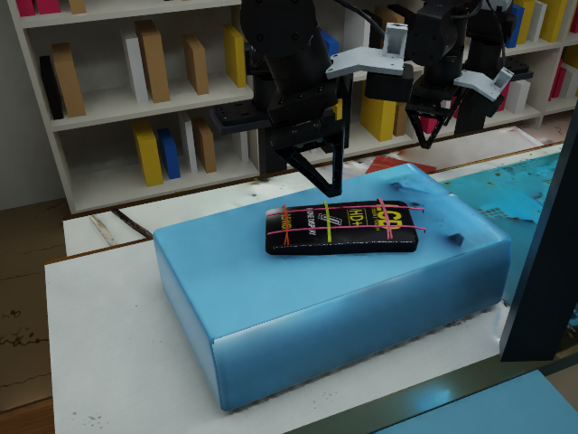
Q: Identify the one closer to the camera: the light-blue box @ (245, 310) or pixel (407, 104).
A: the light-blue box @ (245, 310)
Q: What's the difference between how far pixel (574, 321) is and how far pixel (388, 23) is from the camera (centimetres)? Roughly is fine.
A: 10 centimetres
Q: What is the distance between the camera and the black display box @ (396, 235) (centimetres)? Roughly is fine.
A: 57 centimetres
Q: Which one is more distant from the lens: pixel (294, 406) or pixel (448, 216)?
A: pixel (448, 216)
